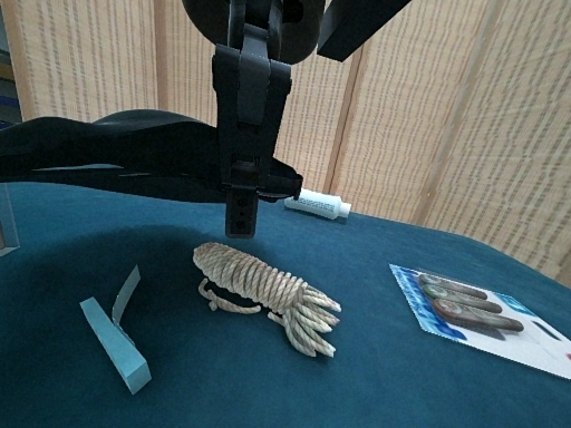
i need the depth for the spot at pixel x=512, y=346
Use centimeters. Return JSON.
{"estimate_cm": 17.3}
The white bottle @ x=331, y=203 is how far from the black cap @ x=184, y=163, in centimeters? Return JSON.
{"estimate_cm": 34.0}
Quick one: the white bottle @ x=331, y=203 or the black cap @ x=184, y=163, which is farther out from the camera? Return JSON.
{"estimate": "white bottle"}
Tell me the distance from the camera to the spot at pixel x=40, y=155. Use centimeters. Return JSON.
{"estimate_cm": 11.9}
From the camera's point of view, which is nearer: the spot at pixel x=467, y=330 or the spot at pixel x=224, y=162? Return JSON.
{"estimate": "spot at pixel x=224, y=162"}
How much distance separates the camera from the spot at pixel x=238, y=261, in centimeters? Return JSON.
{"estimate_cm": 17.8}
